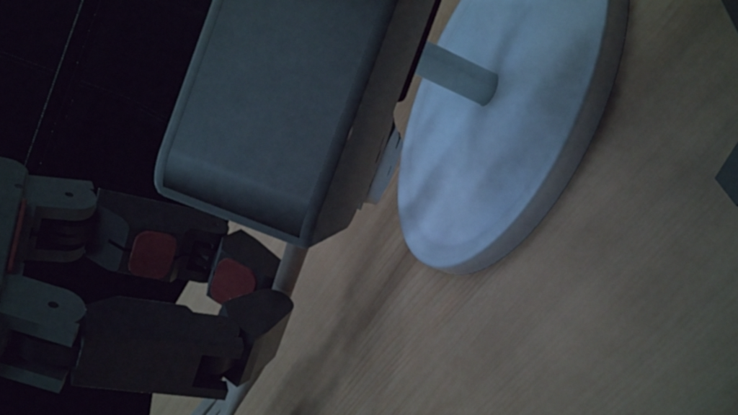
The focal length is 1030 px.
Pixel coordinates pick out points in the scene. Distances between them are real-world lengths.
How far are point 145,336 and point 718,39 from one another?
13.09 inches

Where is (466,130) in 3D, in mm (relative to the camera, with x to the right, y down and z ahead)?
(55, -43, 585)

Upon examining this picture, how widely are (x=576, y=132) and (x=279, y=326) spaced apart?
9.32 inches

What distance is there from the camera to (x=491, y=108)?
0.565 m

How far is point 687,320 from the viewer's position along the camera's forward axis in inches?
15.07

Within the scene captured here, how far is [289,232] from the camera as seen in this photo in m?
0.269

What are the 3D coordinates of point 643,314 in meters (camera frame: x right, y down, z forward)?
(0.108, 0.042, 0.407)

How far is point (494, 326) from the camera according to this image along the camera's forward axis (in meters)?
0.510

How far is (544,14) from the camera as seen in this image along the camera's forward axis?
54.4 centimetres

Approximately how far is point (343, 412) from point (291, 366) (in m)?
0.122

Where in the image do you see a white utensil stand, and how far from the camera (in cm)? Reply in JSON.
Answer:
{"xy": [501, 145], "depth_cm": 54.0}

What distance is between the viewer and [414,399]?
0.563 meters

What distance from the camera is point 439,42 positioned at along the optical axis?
664mm

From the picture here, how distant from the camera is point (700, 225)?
1.291ft

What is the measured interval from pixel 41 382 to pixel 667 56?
1.196 ft

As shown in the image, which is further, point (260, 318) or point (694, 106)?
point (260, 318)

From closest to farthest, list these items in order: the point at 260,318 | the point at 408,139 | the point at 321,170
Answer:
the point at 321,170, the point at 260,318, the point at 408,139

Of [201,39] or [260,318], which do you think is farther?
[260,318]
